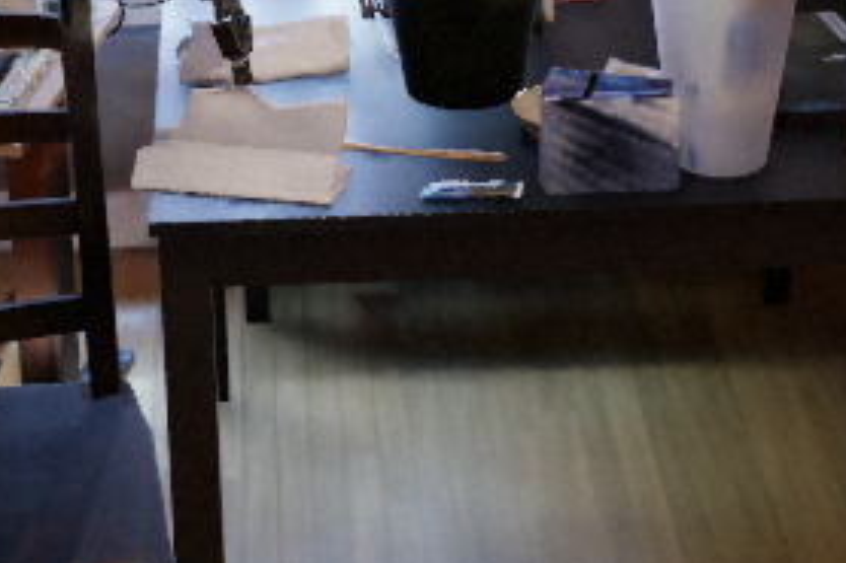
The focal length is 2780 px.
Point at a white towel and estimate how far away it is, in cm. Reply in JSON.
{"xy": [257, 156], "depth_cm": 383.4}
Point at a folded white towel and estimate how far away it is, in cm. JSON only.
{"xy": [290, 47], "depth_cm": 420.5}
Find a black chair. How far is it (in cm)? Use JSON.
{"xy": [86, 500], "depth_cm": 366.4}
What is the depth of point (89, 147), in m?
3.884
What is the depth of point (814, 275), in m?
5.209
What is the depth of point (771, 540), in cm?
434.8
